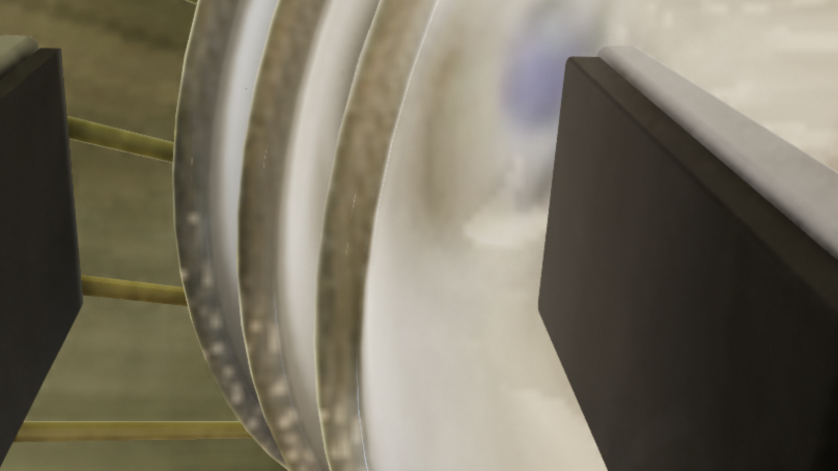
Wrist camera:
> Is pixel (58, 18) on the gripper's right or left side?
Left
> In the camera's picture, would you move the gripper up or down to point at pixel (453, 39)?
Up
> Should the hand be moved left or right to match up with pixel (453, 39)?
Right
> How far off is pixel (453, 39) from whoever took this picture? (in cm) A rough figure will do. Write numbers in words.
Ten centimetres
